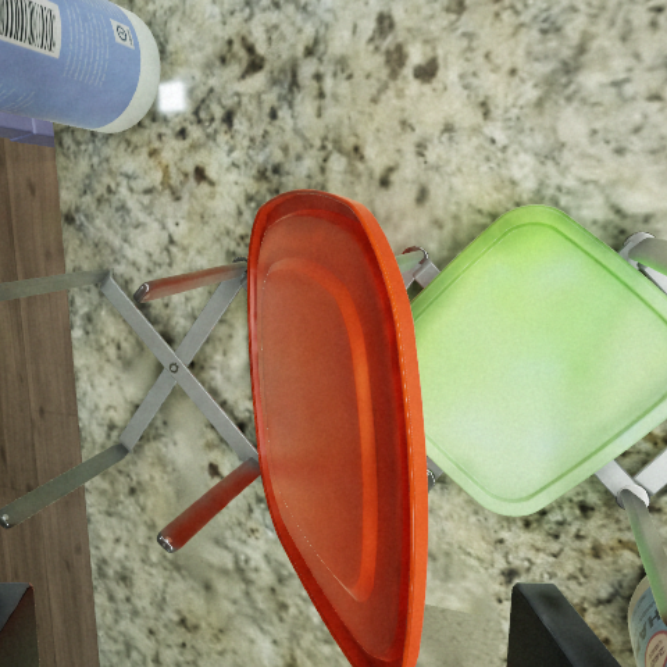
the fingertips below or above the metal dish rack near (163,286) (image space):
below
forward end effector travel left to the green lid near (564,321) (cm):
13.1
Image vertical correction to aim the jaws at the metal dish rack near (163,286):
up
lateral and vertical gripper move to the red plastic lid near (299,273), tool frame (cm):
right: 1.2, then up: 5.5
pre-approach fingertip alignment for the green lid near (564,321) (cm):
right: 12.0, then up: 3.3
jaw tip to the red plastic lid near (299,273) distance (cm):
12.0
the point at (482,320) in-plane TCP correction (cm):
right: 9.2, then up: 3.2
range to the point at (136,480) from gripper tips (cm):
25.6
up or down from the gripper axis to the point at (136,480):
down
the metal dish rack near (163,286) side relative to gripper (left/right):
left
